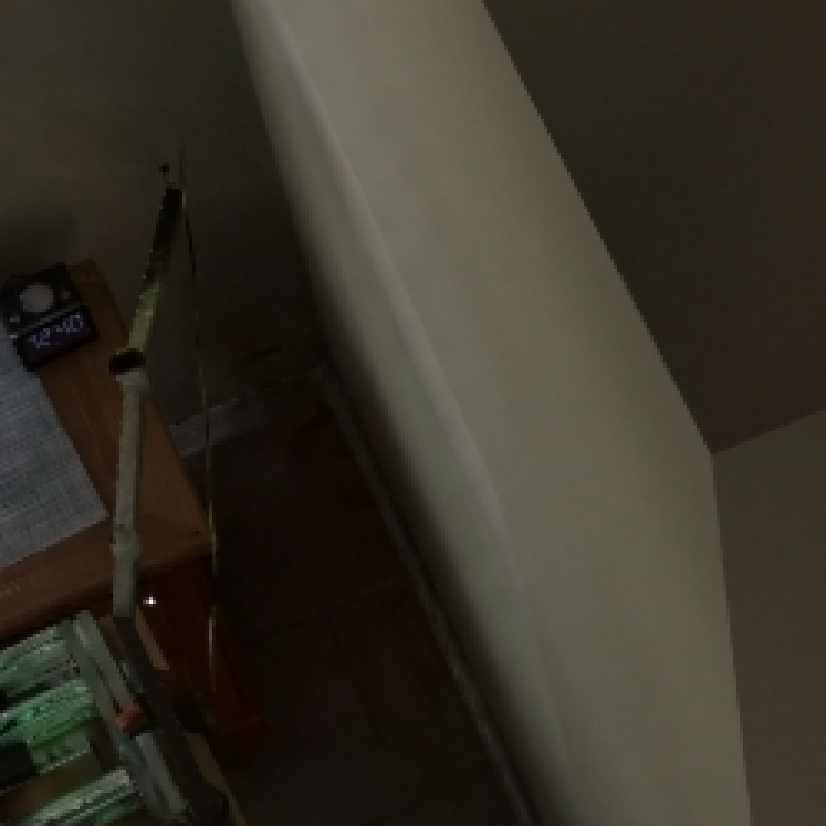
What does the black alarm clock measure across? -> approx. 0.10 m
